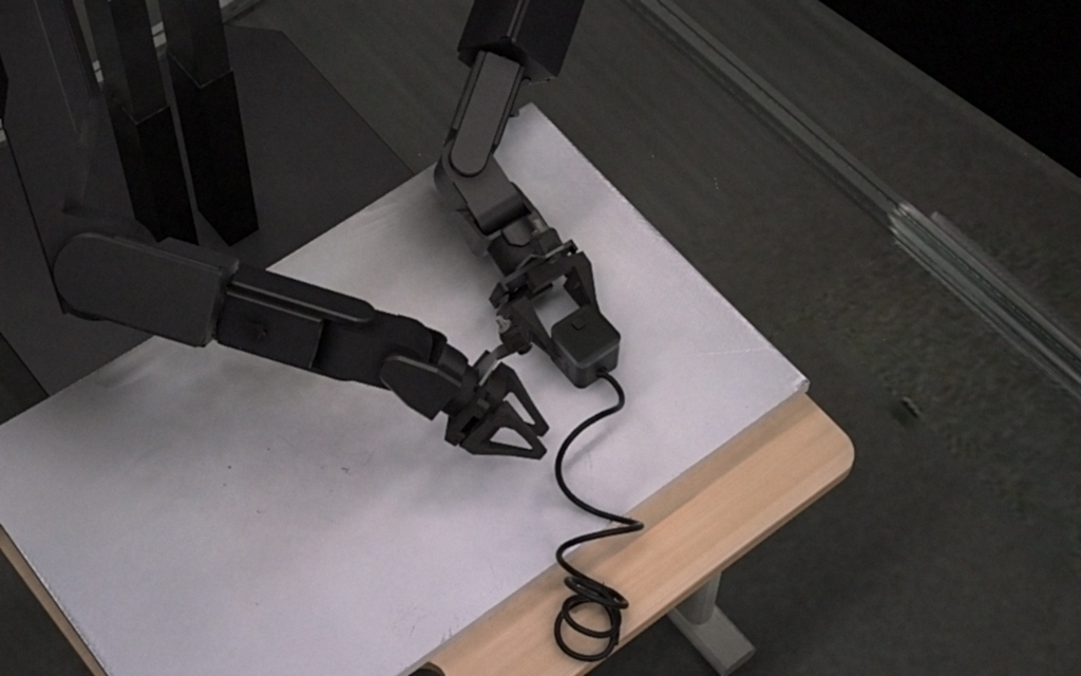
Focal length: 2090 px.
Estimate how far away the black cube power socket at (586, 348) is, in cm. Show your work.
True span ≈ 7.2 cm
Endpoints: (565, 317), (602, 371)
Span in the image = √((602 − 565)² + (371 − 317)²) = 65 px
Distance = focal length × true span ÷ span in the image = 2090 × 7.2 ÷ 65 = 231.5 cm
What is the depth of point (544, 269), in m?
2.289
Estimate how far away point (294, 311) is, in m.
2.103
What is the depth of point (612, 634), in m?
2.133
